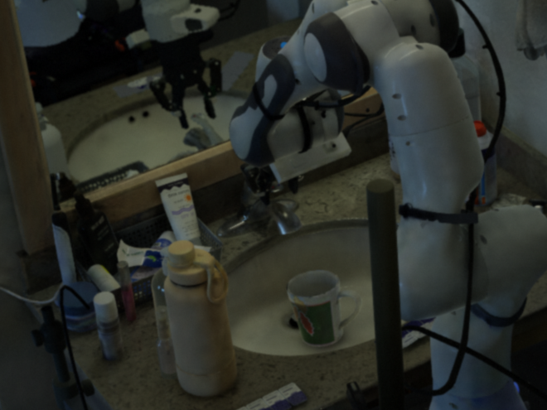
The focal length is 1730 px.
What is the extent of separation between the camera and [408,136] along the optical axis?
7.387 feet

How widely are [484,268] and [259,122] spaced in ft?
1.615

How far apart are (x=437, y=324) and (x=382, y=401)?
1.226 feet

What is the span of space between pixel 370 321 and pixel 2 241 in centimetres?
65.7

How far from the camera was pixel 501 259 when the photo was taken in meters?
2.279

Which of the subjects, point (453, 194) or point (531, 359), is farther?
point (531, 359)

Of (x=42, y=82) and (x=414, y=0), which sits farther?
(x=42, y=82)

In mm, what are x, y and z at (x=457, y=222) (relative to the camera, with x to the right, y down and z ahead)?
(240, 23, 2250)

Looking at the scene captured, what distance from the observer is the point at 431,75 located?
87.93 inches

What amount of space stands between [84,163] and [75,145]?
41mm

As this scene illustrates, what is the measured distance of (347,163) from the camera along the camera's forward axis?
126.25 inches

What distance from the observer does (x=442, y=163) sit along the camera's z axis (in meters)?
2.245

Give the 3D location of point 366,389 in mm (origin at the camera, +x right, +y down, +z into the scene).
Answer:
(145, 288, 2695)

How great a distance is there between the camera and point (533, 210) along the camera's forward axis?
2.325m

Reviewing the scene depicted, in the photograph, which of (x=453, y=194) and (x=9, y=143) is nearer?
(x=453, y=194)

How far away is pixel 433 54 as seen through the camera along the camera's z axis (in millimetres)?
2243

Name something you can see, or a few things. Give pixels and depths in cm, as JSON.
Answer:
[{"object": "mug", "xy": [307, 287], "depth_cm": 304.4}, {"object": "beige bottle", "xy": [200, 362], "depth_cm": 267.4}]

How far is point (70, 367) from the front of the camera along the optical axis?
3009 millimetres
